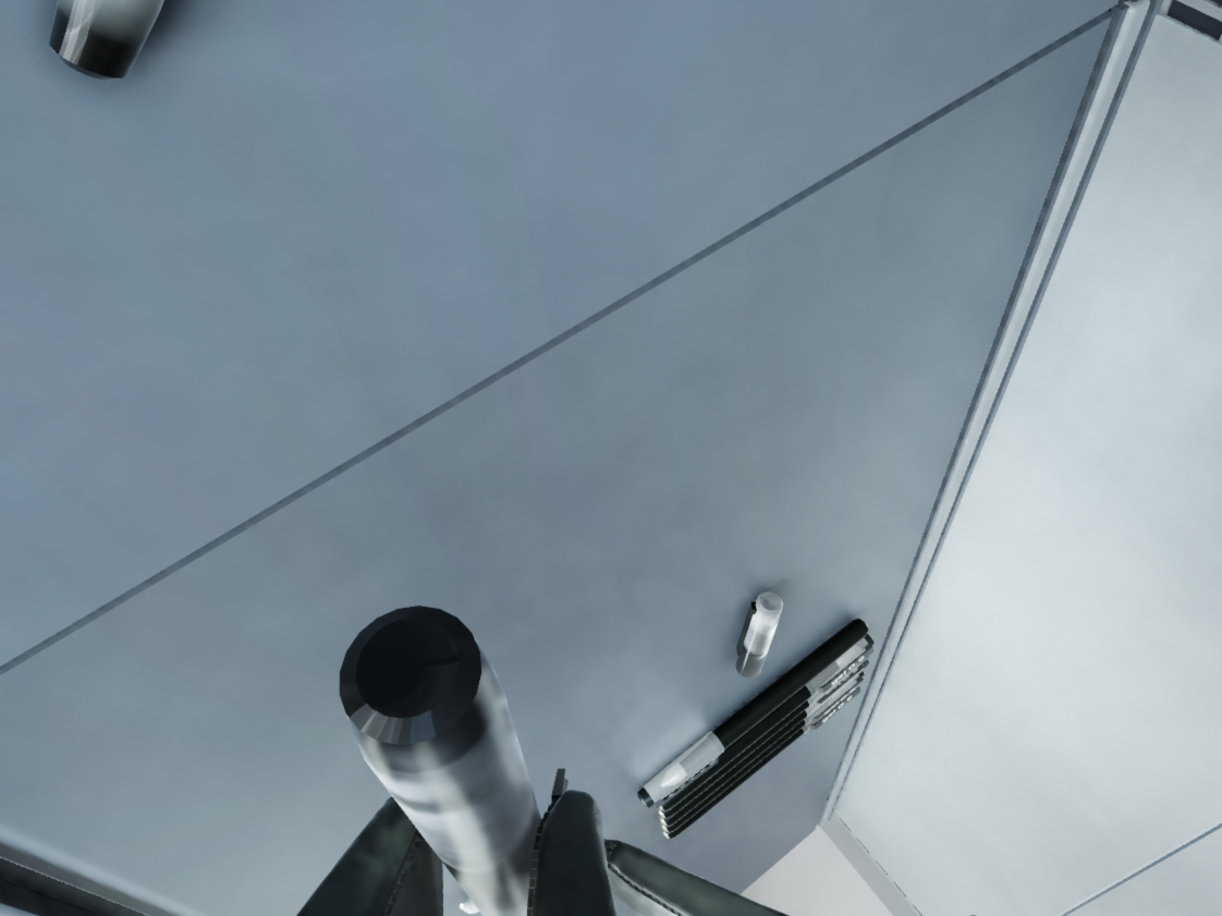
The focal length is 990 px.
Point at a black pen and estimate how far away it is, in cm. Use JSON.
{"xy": [844, 637], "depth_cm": 51.4}
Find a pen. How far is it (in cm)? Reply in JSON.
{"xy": [402, 724], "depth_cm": 5.6}
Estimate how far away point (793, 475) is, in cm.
34.4
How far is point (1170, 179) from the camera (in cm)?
30.2
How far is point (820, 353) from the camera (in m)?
0.29
